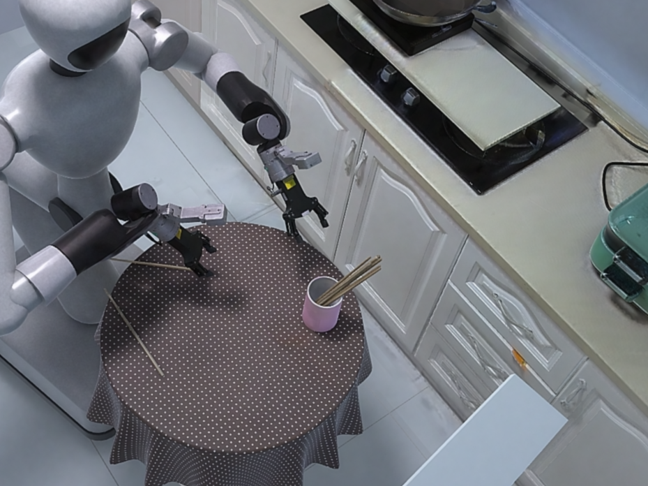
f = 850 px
is the point at (114, 61) more distant from the lens than the point at (25, 215)
No
Depth reading at the cream board @ (483, 109)?
Approximately 2.21 meters.
how far between the point at (37, 120) and the cream board @ (483, 109)
Approximately 1.14 meters.
What's the camera's distance to the point at (480, 41)?
About 2.36 meters from the camera.
whats closer to the camera the point at (51, 56) or the point at (110, 435)
That would be the point at (51, 56).
Estimate depth: the point at (37, 120).
1.60 meters, roughly.
Estimate depth: the point at (469, 8).
About 2.24 meters.
